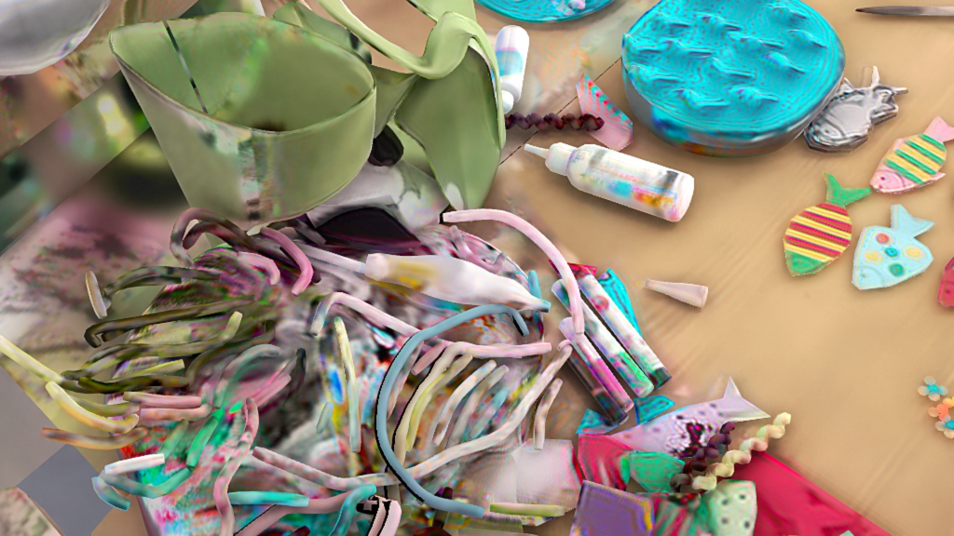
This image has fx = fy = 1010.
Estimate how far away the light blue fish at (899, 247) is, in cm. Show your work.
Actual span: about 4.0 cm
Edge pixels: (857, 245), (928, 249)
Span in pixels = sqrt((928 - 857)^2 + (249 - 245)^2) = 71 px
Depth = focal length * actual span / span in pixels = 1010 * 4.0 / 71 = 56.9 cm
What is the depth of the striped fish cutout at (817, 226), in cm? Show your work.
Actual span: about 3.6 cm
Edge pixels: (794, 216), (850, 240)
Span in pixels = sqrt((850 - 794)^2 + (240 - 216)^2) = 61 px
Depth = focal length * actual span / span in pixels = 1010 * 3.6 / 61 = 59.6 cm
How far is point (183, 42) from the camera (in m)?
0.581
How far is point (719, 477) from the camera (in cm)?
52.9
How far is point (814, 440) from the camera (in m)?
0.541
